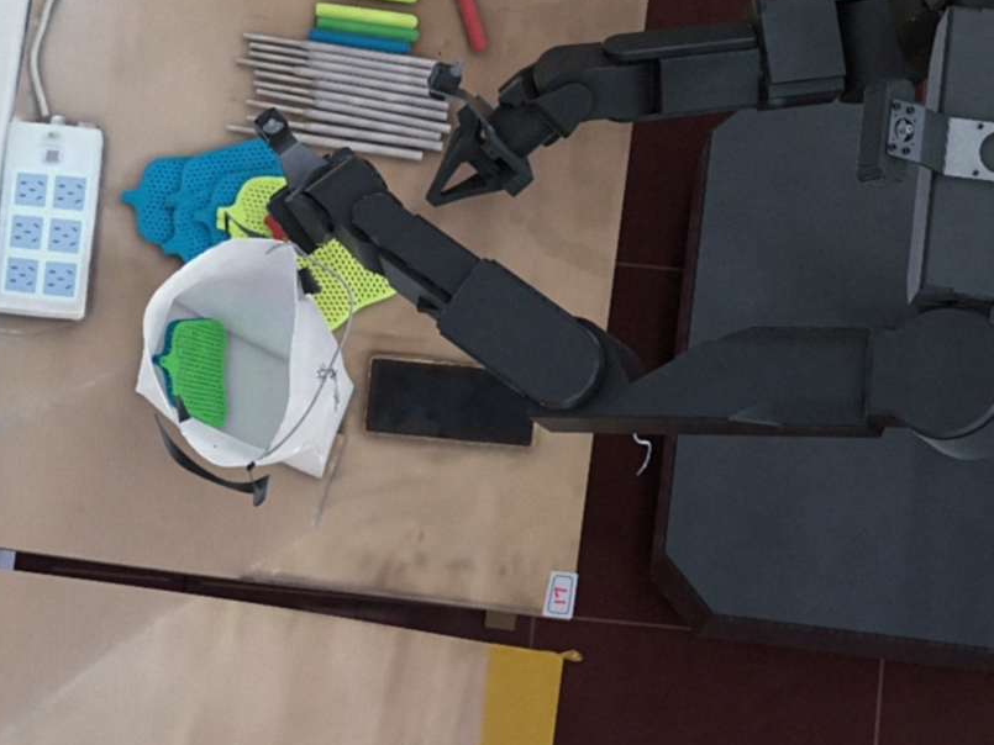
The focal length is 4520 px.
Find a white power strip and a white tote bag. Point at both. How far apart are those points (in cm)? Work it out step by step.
White power strip: pixel (53, 254), depth ≈ 449.9 cm
White tote bag: pixel (313, 391), depth ≈ 427.8 cm
Gap across the image ≈ 29.4 cm
Depth gap = 449.9 - 427.8 = 22.1 cm
Total distance = √(gap across the image² + depth gap²) = √(29.4² + 22.1²) = 36.8 cm
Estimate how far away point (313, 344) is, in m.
4.276
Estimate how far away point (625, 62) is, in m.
4.392
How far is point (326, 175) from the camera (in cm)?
432.5
